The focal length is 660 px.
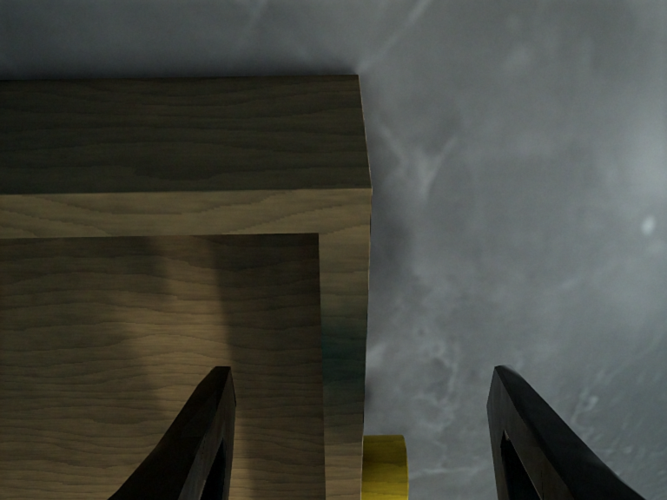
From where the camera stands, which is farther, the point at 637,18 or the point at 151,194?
the point at 637,18

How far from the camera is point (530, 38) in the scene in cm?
12.2

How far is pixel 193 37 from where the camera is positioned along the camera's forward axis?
0.121m

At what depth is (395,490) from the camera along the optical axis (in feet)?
0.548

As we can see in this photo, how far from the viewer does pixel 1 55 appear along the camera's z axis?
12.2 centimetres

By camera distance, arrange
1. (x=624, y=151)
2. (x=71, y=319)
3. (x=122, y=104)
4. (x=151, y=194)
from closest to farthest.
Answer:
1. (x=151, y=194)
2. (x=122, y=104)
3. (x=624, y=151)
4. (x=71, y=319)

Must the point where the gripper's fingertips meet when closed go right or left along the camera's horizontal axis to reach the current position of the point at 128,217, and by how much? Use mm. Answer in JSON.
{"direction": "left", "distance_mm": 37}

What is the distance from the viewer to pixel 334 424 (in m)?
0.131

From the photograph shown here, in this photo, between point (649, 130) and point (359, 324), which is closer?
point (359, 324)

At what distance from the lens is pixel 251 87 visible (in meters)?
0.121

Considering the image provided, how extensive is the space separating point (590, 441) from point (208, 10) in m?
0.169

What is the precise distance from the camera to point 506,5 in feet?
0.388

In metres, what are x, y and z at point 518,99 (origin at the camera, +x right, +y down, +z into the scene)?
(0.037, -0.030, 0.130)

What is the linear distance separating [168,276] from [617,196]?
0.103 meters

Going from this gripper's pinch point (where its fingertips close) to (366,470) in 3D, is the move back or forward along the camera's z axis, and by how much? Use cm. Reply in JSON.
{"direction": "forward", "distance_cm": 2.5}

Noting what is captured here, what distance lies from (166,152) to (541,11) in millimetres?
72

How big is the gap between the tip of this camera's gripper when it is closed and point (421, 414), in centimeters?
5.9

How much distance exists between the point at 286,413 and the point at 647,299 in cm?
10.1

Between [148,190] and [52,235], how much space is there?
0.058 feet

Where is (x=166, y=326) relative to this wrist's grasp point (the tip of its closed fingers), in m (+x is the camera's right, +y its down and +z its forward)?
(-0.047, -0.010, 0.020)

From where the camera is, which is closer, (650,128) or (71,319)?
(650,128)

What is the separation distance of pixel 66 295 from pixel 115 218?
67 mm

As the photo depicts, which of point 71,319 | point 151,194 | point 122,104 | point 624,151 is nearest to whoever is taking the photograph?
point 151,194

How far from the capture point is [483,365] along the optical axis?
0.593ft

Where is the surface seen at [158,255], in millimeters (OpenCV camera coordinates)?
(-39, 1, 148)

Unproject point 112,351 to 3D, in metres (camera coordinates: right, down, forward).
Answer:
(-0.056, 0.026, 0.167)

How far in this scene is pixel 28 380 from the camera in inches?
6.85
